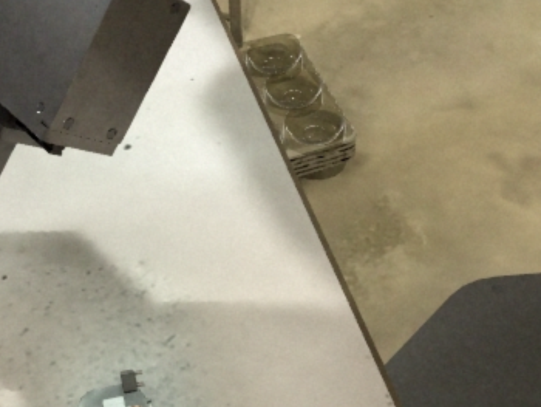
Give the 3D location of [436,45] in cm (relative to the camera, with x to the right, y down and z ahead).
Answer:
(34.0, -32.4, 209.1)

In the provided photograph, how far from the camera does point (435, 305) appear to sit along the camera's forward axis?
5.105 ft

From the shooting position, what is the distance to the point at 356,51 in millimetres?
2083

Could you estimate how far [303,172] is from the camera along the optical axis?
5.734ft

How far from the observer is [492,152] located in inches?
72.08

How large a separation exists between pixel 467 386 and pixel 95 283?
558 millimetres

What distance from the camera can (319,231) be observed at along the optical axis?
52.9cm

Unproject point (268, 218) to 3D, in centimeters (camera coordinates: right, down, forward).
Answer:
(-0.1, 0.9, 53.6)

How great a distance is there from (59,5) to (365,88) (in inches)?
63.83

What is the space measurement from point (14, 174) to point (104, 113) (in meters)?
0.182

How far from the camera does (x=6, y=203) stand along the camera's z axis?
1.800 ft

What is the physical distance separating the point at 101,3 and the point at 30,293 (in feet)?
0.591

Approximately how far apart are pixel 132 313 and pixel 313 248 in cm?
10.2

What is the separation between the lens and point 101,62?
390mm

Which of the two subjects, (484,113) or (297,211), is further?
(484,113)

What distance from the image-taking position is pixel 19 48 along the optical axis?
0.405 meters

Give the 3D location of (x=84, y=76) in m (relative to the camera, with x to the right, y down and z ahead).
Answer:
(-0.074, -0.051, 0.387)

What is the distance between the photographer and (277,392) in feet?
1.472

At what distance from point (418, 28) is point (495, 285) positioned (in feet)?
3.850
